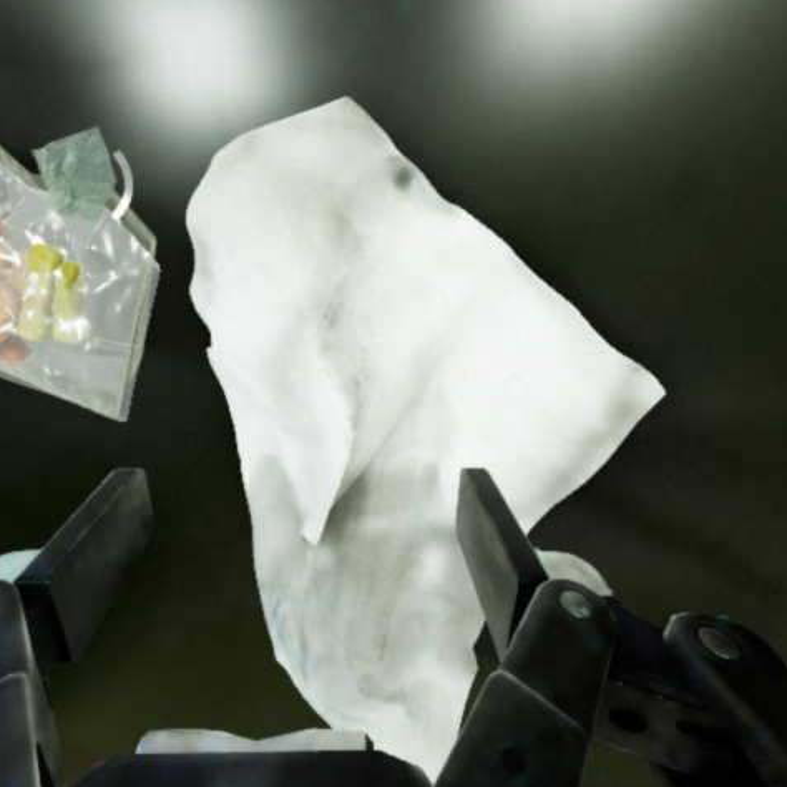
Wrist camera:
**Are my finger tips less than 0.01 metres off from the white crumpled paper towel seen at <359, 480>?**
No

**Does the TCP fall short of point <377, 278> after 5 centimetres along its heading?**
No

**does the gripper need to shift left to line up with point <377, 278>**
No

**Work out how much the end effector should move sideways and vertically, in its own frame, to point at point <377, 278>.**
Right 0.022 metres / up 0.055 metres

